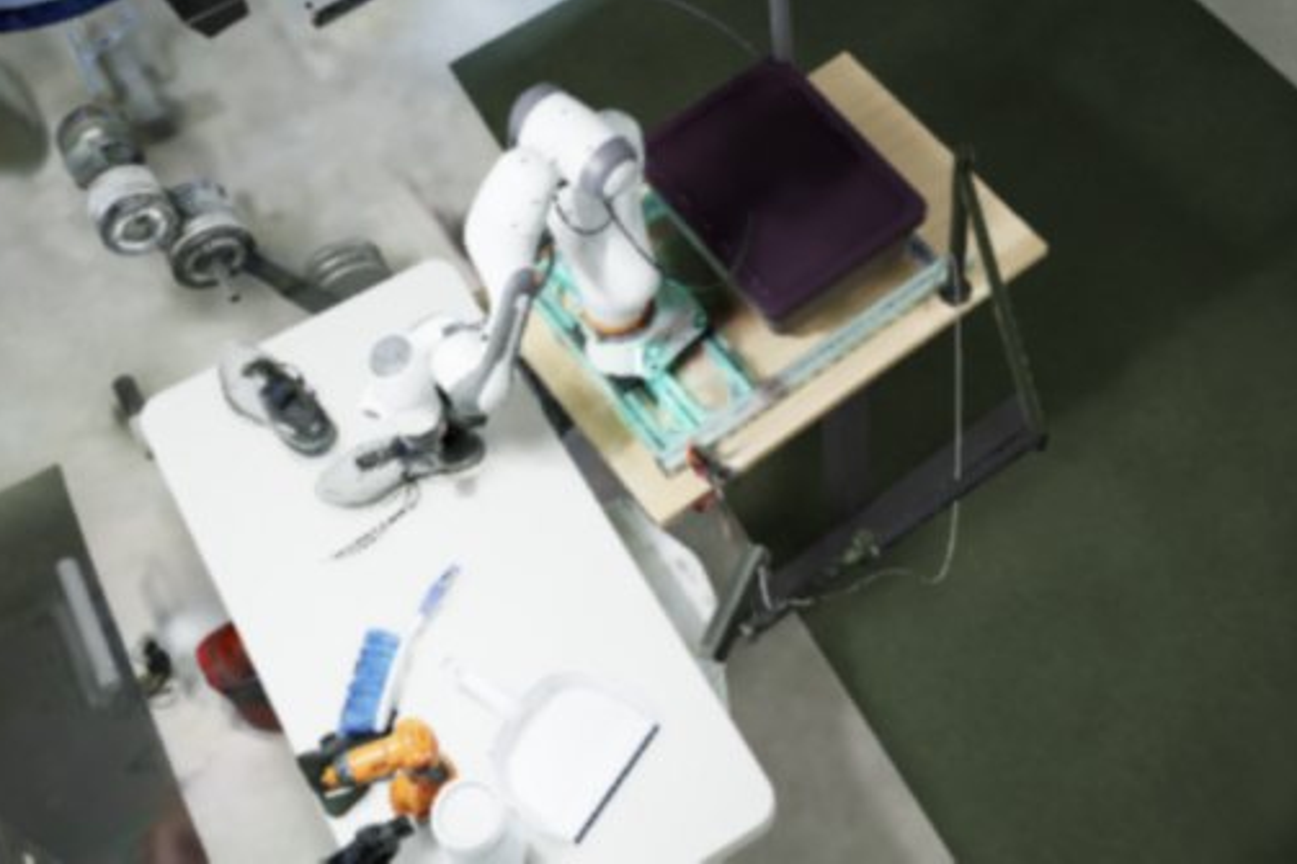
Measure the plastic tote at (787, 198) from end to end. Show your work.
Physical size ≈ 47.3 cm
Endpoints: (700, 98), (862, 283)
Apparent size = √((862 - 700)² + (283 - 98)²) = 246 px
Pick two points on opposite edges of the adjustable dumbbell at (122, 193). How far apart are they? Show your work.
Physical size ≈ 30.1 cm
Endpoints: (80, 108), (151, 252)
Apparent size = √((151 - 80)² + (252 - 108)²) = 161 px
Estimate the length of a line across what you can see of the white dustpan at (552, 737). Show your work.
Physical size ≈ 33.6 cm
Endpoints: (443, 661), (618, 784)
Apparent size = √((618 - 443)² + (784 - 661)²) = 214 px
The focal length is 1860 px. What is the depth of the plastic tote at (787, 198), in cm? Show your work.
Depth = focal length · physical size / apparent size = 1860 · 47.3 / 246 = 357.6 cm
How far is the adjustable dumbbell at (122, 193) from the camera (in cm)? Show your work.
Depth = focal length · physical size / apparent size = 1860 · 30.1 / 161 = 347.7 cm
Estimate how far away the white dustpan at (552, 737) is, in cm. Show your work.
Depth = focal length · physical size / apparent size = 1860 · 33.6 / 214 = 292.0 cm
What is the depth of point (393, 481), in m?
3.12
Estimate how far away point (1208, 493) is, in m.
4.06
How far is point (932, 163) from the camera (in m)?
3.67
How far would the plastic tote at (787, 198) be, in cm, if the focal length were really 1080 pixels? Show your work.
Depth = focal length · physical size / apparent size = 1080 · 47.3 / 246 = 207.7 cm
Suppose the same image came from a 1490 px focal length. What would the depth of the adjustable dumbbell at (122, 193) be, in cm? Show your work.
Depth = focal length · physical size / apparent size = 1490 · 30.1 / 161 = 278.6 cm
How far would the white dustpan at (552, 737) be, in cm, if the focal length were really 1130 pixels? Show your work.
Depth = focal length · physical size / apparent size = 1130 · 33.6 / 214 = 177.4 cm
